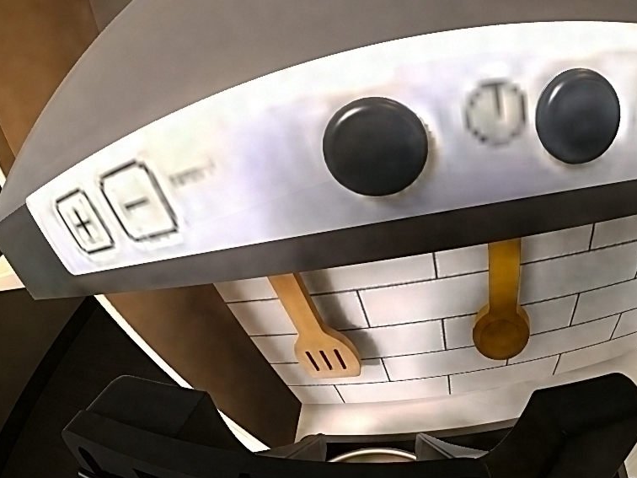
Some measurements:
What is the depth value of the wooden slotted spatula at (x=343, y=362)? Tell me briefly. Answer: Around 21.8 cm.
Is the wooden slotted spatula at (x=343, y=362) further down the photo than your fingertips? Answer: No.
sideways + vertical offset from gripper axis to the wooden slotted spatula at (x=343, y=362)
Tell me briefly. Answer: Move 1.9 cm to the left and 1.6 cm down.
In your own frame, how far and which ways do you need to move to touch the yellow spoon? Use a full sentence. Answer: Travel 7.5 cm to the right, 1.7 cm up and 6.3 cm forward.
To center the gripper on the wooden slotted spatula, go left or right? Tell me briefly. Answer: Left, I think.
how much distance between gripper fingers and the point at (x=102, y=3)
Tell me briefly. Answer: Distance is 26.5 cm.
